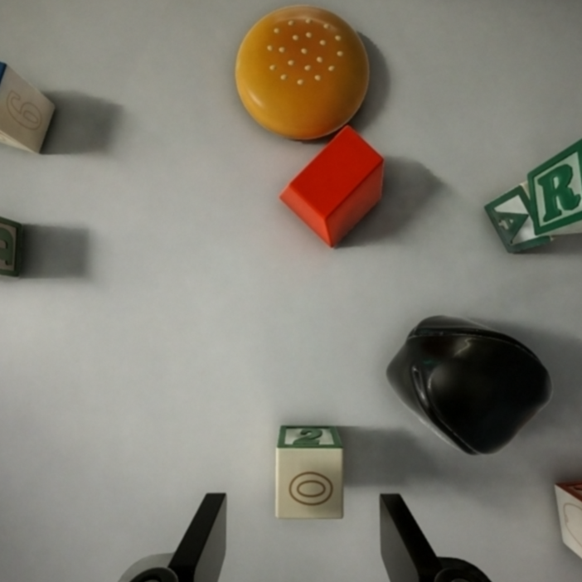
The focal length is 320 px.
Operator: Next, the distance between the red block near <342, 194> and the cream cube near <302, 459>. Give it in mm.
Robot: 119
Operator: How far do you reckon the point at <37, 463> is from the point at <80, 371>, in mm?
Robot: 52
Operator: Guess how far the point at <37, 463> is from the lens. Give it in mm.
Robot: 169
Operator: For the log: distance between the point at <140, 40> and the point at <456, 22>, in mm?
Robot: 181
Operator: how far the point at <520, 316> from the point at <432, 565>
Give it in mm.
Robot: 141
